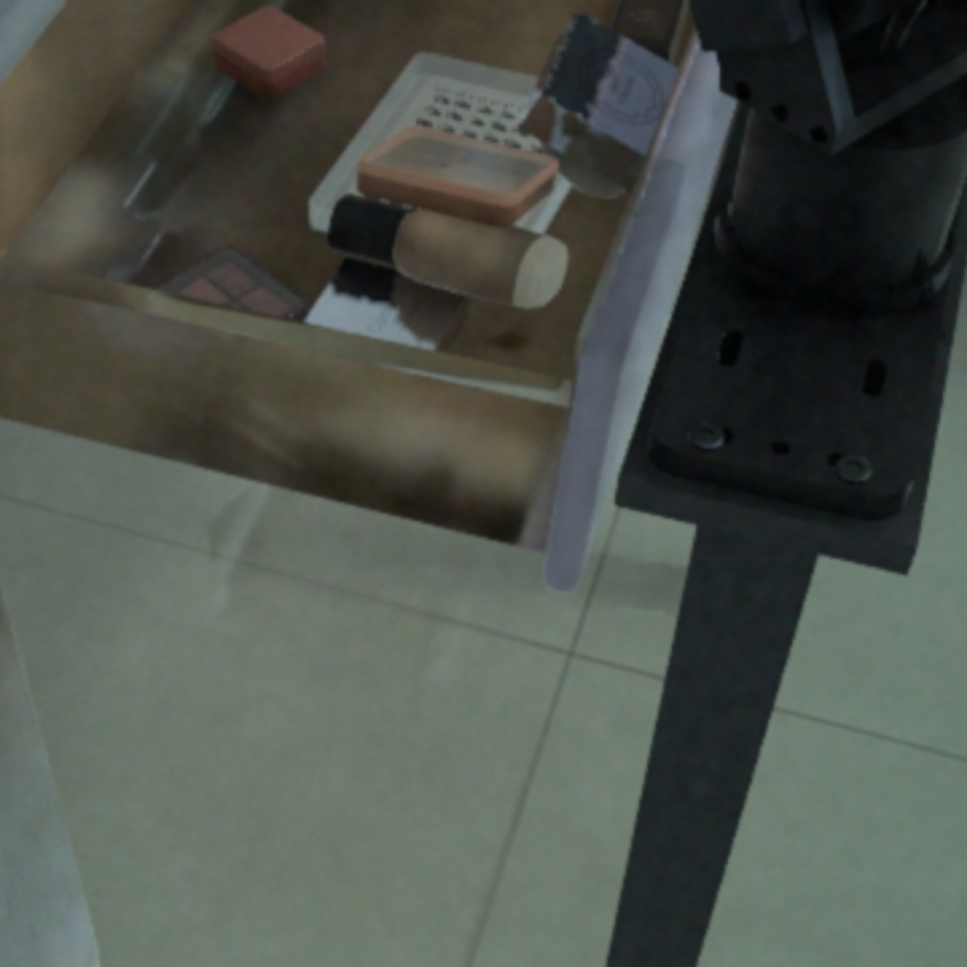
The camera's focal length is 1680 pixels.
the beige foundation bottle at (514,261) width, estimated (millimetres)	31
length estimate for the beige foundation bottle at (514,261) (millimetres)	73
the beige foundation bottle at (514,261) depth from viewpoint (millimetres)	697
